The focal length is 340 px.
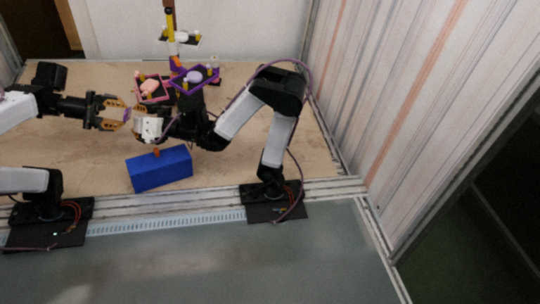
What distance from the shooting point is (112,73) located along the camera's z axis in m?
1.394

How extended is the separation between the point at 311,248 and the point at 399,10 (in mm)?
677

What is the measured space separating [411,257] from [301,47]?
1258 mm

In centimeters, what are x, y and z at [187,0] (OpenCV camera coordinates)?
(-34.1, -62.5, 141.3)

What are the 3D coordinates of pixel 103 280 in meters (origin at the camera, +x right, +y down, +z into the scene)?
(-0.403, 0.310, 0.826)

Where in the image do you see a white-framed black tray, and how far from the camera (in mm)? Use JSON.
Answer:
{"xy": [196, 42], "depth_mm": 1119}

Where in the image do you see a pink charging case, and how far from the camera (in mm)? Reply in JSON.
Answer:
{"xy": [152, 85], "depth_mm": 1093}

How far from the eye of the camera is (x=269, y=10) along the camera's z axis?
1.498 metres

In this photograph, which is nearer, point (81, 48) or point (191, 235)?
point (191, 235)

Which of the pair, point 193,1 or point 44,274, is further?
point 193,1

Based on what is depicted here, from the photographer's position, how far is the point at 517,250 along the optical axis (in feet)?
5.808

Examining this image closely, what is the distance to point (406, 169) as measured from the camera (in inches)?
35.72

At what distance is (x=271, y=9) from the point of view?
149.5cm

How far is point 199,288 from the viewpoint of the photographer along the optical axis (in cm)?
83.8

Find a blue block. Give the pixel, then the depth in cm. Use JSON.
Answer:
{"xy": [144, 169], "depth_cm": 96.7}

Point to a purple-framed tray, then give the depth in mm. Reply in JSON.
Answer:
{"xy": [207, 76], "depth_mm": 1095}

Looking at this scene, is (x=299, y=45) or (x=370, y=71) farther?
(x=299, y=45)

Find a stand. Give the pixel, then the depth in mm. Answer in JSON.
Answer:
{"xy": [172, 28], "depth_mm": 1000}

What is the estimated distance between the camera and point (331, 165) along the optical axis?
1.177m

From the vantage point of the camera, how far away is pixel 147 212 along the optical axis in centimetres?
97.1

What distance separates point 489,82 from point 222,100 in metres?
0.931

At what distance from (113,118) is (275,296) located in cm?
82.8
